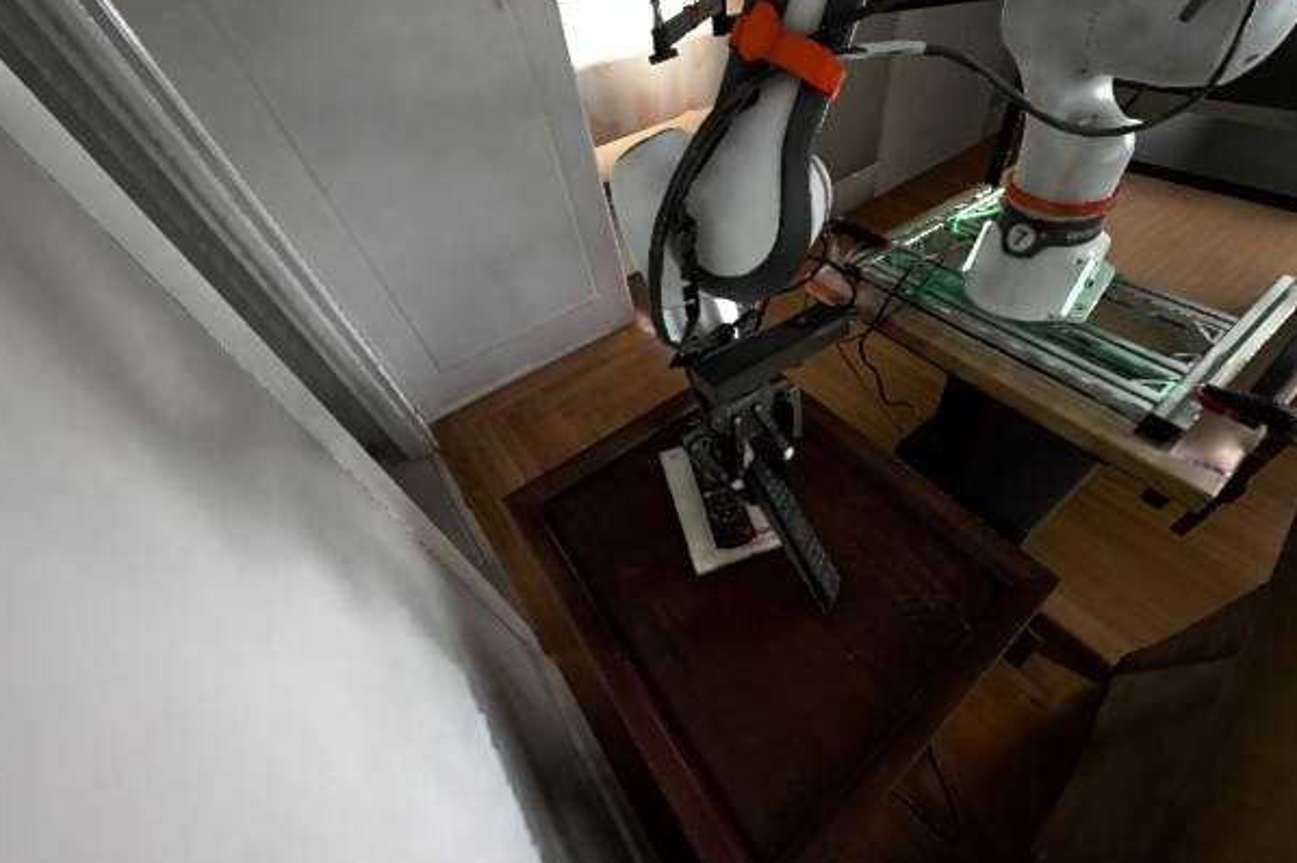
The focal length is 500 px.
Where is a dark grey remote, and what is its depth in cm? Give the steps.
Position in the image: (771, 493)
Opposite edges: (751, 460), (834, 602)
Size in the image = sqrt((834 - 751)^2 + (602 - 460)^2) = 164 px
Actual size: about 17.4 cm
Depth = focal length * actual size / size in the image = 500 * 17.4 / 164 = 53.0 cm
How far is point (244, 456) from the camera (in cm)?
36.3
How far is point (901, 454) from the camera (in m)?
1.28
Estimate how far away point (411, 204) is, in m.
1.34
